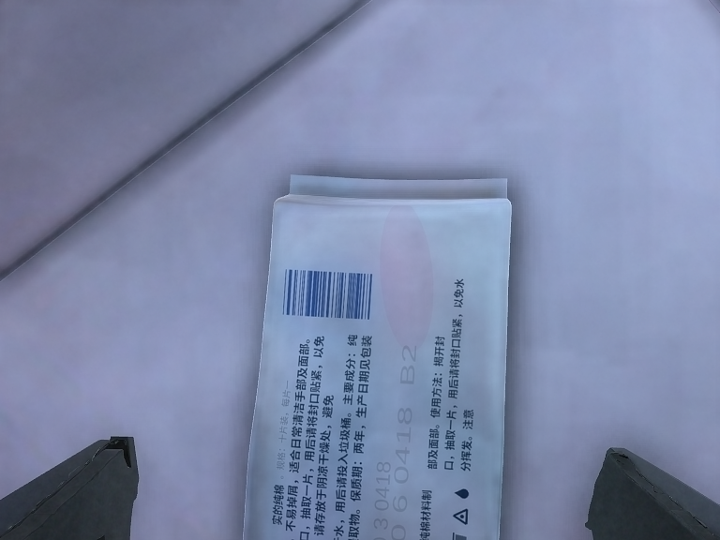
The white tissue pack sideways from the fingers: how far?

0.006 m to the right

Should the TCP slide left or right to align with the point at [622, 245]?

right

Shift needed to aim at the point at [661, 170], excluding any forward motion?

0.058 m to the right, 0.035 m up

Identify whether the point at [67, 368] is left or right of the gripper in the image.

left

